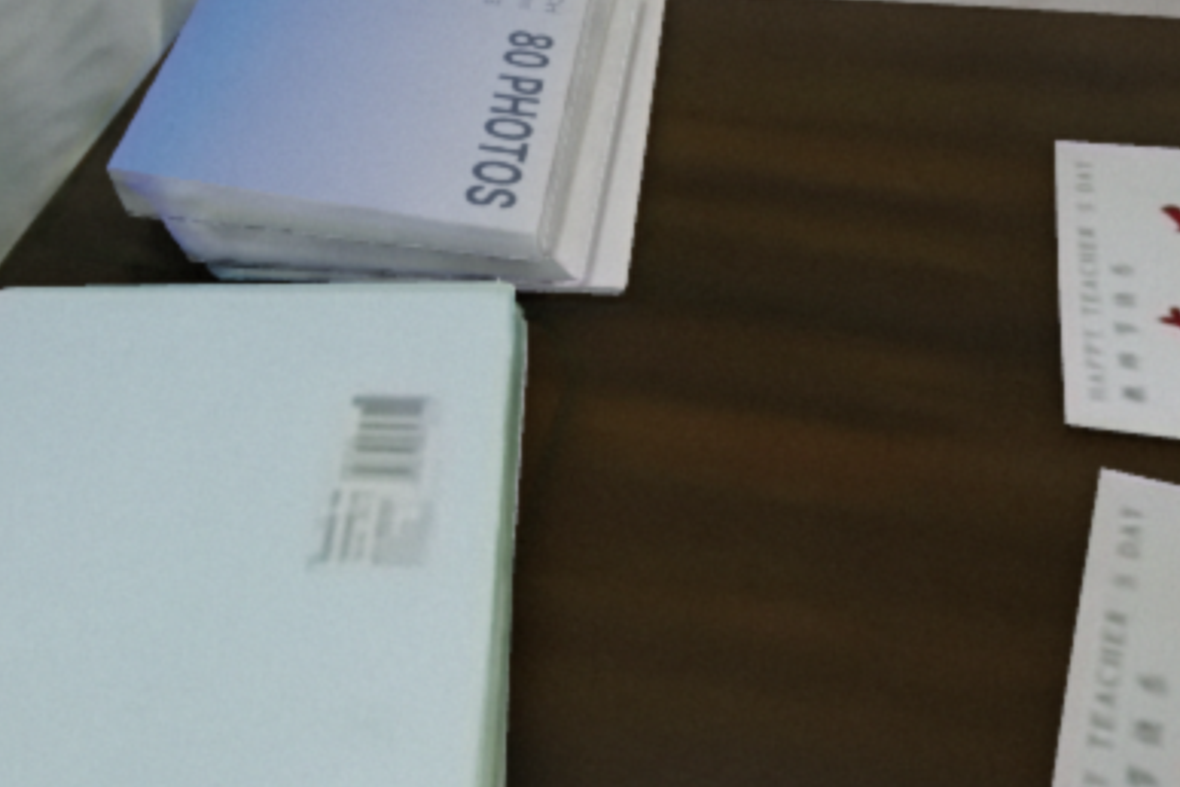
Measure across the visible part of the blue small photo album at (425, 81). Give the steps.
True size: about 12.1 cm
Opposite edges: (174, 47), (572, 102)
Size in the image = sqrt((572 - 174)^2 + (102 - 47)^2) = 402 px
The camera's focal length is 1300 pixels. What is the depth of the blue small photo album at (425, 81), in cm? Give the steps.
Distance from the camera = focal length * true size / size in the image = 1300 * 12.1 / 402 = 39.1 cm
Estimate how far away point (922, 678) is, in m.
0.271
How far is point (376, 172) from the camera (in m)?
0.361
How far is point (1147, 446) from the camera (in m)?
0.303
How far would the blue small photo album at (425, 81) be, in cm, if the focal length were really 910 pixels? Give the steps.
Distance from the camera = focal length * true size / size in the image = 910 * 12.1 / 402 = 27.4 cm
